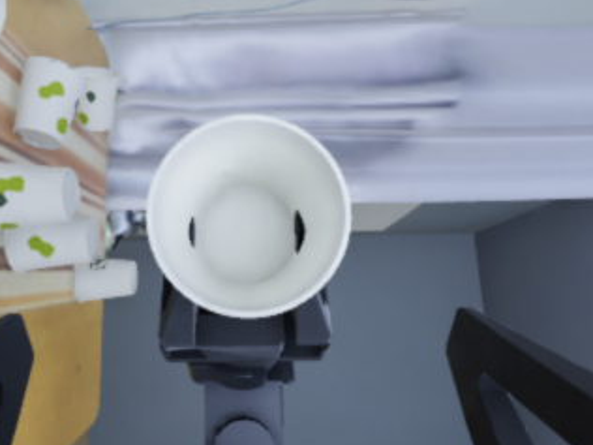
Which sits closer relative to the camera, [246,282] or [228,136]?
[228,136]

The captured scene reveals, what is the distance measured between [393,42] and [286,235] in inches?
32.53

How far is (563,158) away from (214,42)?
2.338ft

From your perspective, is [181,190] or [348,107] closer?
[181,190]

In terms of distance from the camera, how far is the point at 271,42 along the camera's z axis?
96.8cm

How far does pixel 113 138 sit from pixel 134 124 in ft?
0.16

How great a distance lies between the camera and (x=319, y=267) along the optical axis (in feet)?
0.59

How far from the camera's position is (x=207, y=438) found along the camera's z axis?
0.34m

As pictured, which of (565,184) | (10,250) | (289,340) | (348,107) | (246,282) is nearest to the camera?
(246,282)

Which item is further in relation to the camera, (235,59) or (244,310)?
(235,59)

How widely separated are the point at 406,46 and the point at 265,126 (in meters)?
0.87

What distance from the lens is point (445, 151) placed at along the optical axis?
34.96 inches

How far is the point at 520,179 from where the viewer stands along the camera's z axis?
962 millimetres

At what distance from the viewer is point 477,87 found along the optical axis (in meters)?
0.87

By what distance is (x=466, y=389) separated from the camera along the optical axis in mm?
109

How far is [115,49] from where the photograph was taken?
0.94m

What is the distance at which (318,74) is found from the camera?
2.804 ft

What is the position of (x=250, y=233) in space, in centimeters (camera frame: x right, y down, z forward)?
(-2.6, 0.6, 24.5)

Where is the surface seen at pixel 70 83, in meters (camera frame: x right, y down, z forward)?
(-0.258, -0.157, 0.510)

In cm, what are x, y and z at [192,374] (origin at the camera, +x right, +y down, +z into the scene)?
(-7.3, 10.3, 31.7)

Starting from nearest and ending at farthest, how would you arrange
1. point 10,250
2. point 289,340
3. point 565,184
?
1. point 289,340
2. point 10,250
3. point 565,184

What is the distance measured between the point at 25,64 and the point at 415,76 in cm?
62.7

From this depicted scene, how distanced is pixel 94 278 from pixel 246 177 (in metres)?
0.53
